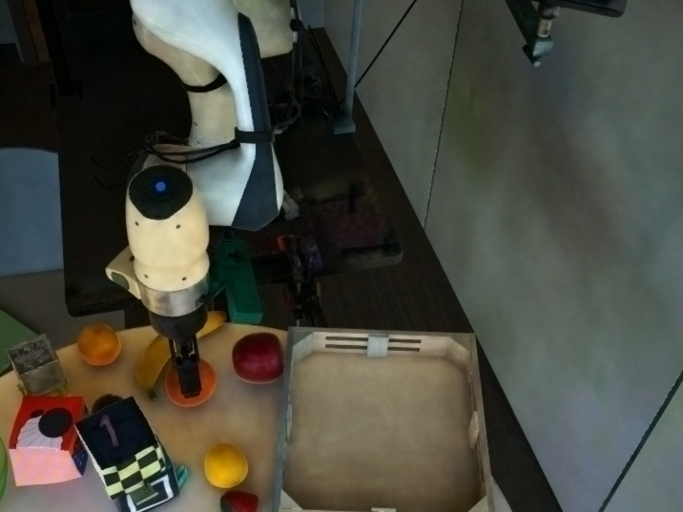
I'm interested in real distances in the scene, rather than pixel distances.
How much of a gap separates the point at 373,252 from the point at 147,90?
66.8 centimetres

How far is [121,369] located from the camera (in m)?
1.219

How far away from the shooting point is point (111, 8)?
181.7 centimetres

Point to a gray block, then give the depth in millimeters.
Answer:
[30,368], 1087 millimeters

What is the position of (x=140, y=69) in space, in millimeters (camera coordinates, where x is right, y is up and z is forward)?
(-450, 419, 1814)

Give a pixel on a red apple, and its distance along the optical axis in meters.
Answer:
[258, 365], 1.158 meters

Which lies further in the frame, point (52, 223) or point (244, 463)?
point (52, 223)

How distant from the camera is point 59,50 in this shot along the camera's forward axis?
1.652 metres

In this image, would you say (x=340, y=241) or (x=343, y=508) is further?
(x=340, y=241)

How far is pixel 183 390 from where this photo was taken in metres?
1.054

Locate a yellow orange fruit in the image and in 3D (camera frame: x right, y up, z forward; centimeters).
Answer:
[98,347], at (-35.5, -13.4, 118.6)

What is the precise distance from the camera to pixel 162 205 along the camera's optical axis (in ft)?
2.902

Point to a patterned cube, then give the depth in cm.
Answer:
[133,459], 94.6 cm

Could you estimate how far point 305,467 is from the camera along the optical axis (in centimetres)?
111.3

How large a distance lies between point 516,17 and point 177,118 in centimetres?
78.1

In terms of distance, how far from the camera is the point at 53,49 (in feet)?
5.397

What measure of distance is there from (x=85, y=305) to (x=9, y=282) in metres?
0.932

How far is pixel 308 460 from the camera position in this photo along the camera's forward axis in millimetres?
1120

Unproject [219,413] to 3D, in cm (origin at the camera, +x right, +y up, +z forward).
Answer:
(-17.6, -22.8, 117.3)

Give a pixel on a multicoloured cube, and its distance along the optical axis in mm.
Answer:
(60,456), 984 mm

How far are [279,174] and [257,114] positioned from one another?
0.086 meters

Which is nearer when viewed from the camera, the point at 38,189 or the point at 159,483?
the point at 159,483

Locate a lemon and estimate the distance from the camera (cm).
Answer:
(217, 471), 105.8 cm
